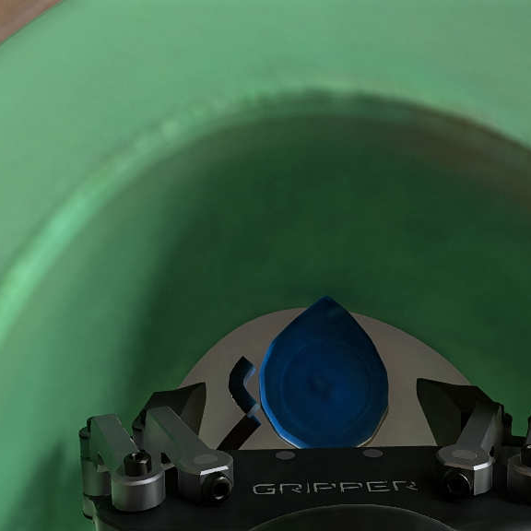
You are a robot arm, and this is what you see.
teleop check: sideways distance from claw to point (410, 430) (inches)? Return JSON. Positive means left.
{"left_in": -1.6}
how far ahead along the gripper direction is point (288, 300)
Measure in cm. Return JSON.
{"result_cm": 2.3}
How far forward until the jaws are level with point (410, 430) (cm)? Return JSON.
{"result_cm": 0.7}
